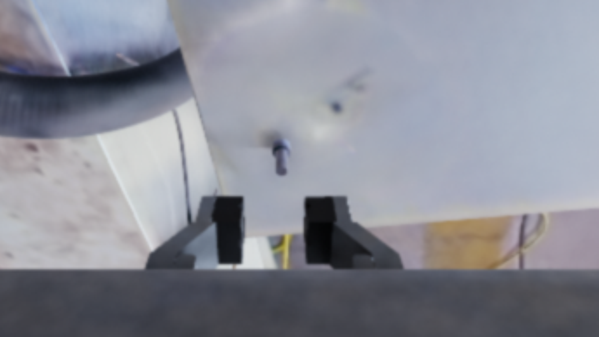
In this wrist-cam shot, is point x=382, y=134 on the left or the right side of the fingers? right
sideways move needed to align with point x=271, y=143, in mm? left 1 mm
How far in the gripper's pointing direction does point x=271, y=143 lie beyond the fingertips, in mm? 49 mm
